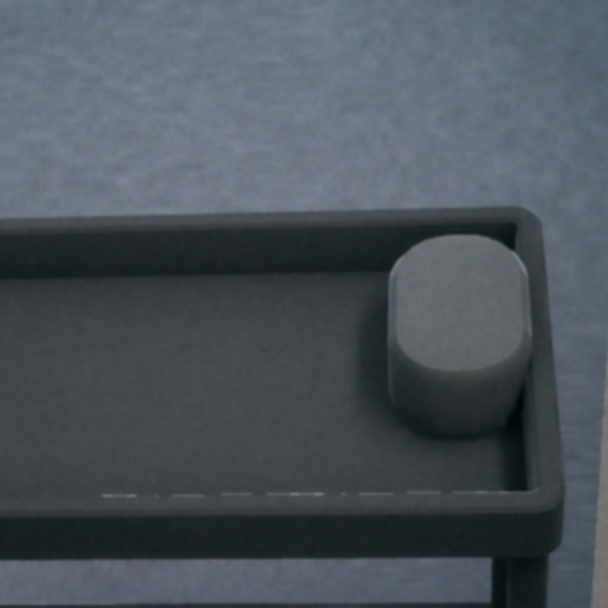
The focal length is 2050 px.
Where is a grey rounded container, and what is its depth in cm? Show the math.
Position in the image: (453, 363)
Endpoints: (388, 335), (531, 335)
Span in the image = 531 - 388 = 143 px
Actual span ≈ 6.4 cm
Depth = focal length · actual span / span in the image = 2050 · 6.4 / 143 = 91.7 cm
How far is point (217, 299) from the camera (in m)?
1.009
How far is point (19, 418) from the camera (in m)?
0.959
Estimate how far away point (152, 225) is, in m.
1.009
